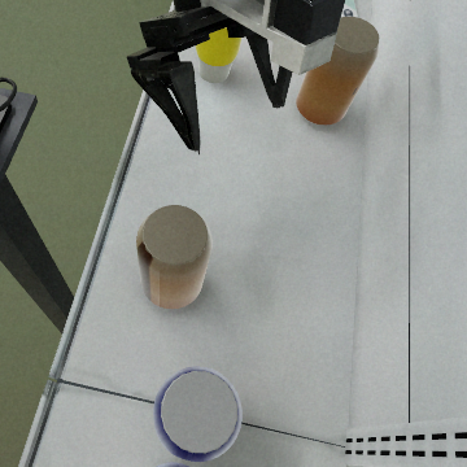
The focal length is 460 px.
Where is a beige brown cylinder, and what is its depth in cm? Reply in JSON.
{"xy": [164, 245], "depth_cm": 37.4}
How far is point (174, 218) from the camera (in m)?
0.39
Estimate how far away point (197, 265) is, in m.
0.38
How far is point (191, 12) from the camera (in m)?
0.31
